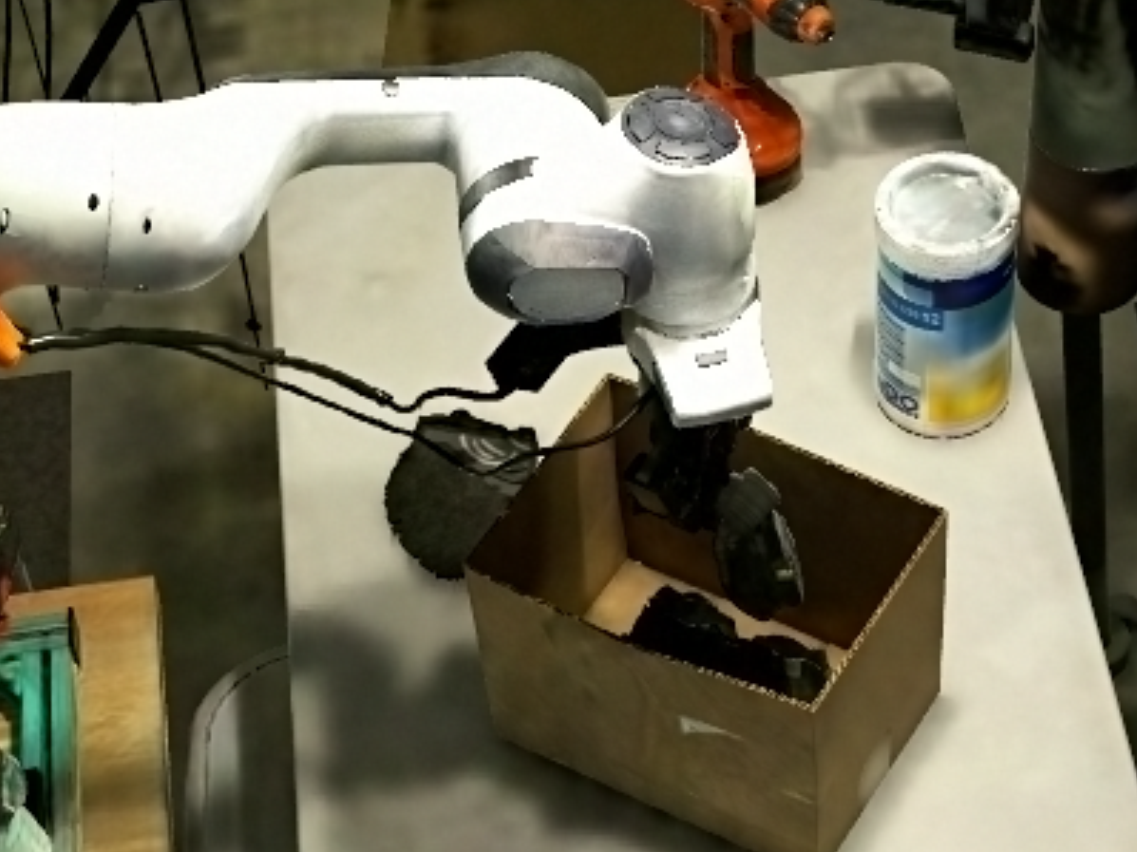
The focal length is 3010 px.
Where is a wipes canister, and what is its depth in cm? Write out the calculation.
Position in the image: (953, 369)
Opposite edges: (875, 341), (1011, 341)
Size in pixels = 1011 − 875 = 136 px
Physical size ≈ 10.4 cm
Distance = focal length × physical size / size in pixels = 3010 × 10.4 / 136 = 230.2 cm
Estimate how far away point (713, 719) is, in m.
2.032
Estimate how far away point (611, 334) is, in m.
1.891
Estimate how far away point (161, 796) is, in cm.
239.0
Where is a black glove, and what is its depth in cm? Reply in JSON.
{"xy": [736, 522], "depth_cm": 200.3}
